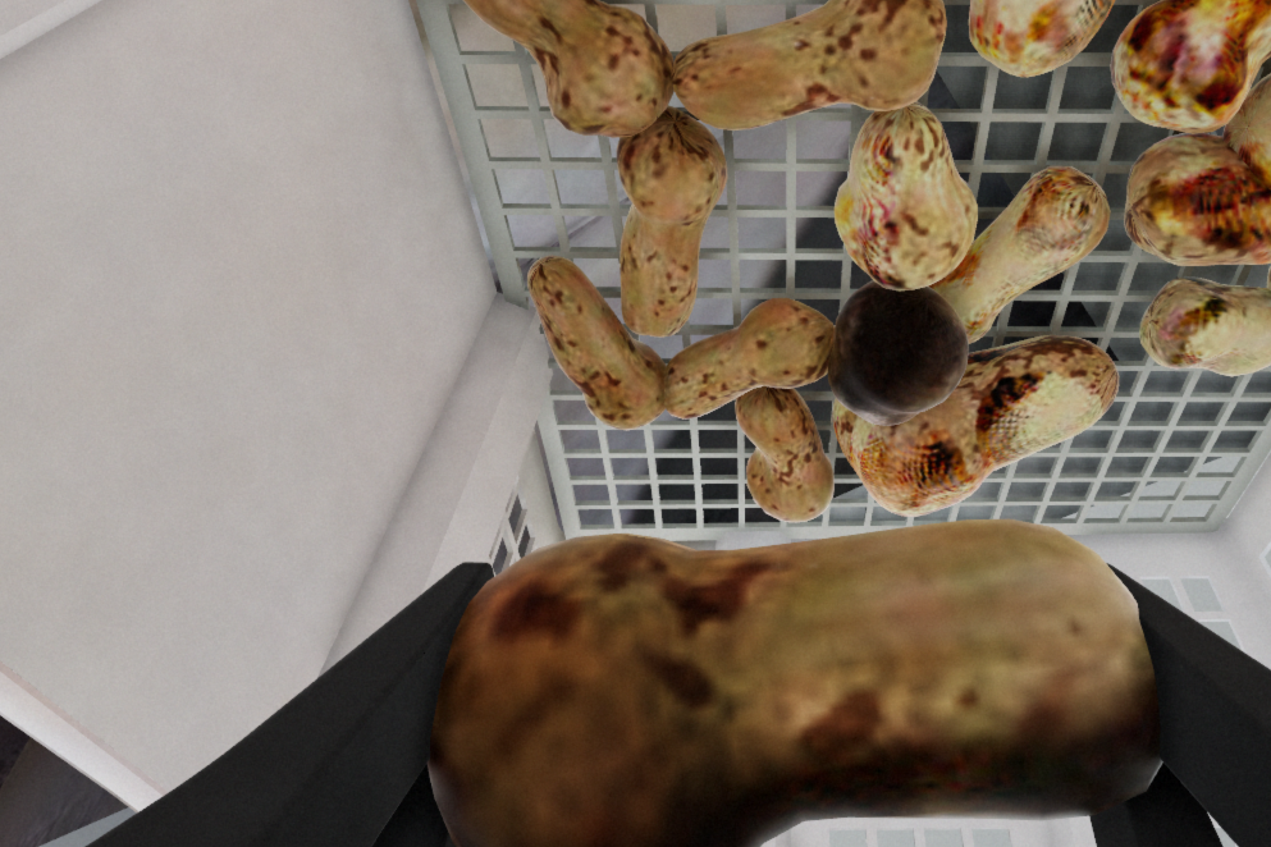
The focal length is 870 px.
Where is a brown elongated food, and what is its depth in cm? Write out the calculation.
Location: (935, 681)
Endpoints: (430, 779), (1148, 649)
Apparent size = sqrt((1148 - 430)**2 + (779 - 649)**2) = 730 px
Physical size ~ 5.6 cm
Distance from the camera = focal length * physical size / apparent size = 870 * 5.6 / 730 = 6.7 cm
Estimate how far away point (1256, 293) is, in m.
0.252
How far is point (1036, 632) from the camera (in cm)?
6.7
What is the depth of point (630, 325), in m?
0.252
